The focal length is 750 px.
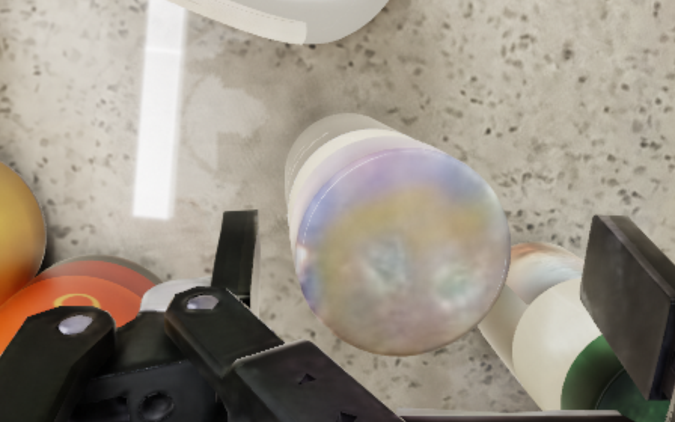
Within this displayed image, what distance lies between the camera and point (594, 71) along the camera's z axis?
287 mm

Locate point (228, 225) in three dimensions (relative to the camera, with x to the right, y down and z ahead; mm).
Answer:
(-22, 3, 149)

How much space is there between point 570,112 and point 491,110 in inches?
1.19

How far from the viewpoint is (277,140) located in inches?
11.13

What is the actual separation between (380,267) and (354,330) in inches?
0.58

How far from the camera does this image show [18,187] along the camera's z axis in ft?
0.864

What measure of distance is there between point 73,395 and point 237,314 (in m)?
0.026

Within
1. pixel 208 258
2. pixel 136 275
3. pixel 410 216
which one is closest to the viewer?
pixel 410 216

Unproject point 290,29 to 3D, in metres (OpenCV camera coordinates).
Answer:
(-0.012, -0.047, 0.195)

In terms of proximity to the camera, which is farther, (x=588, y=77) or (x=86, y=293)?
(x=588, y=77)

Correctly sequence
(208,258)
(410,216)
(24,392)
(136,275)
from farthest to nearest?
(208,258) → (136,275) → (410,216) → (24,392)

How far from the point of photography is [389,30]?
10.96 inches

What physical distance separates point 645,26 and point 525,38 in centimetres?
4.6

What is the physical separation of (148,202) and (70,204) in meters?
0.029

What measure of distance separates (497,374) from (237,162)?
135 millimetres

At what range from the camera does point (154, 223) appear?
285mm

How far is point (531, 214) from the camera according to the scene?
0.295m

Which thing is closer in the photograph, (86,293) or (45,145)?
(86,293)

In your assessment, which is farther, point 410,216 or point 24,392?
point 410,216

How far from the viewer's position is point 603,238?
0.514 feet

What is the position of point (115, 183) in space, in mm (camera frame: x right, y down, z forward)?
(-83, -10, 281)

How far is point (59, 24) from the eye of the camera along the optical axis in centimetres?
26.9

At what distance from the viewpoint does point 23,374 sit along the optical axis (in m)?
0.098
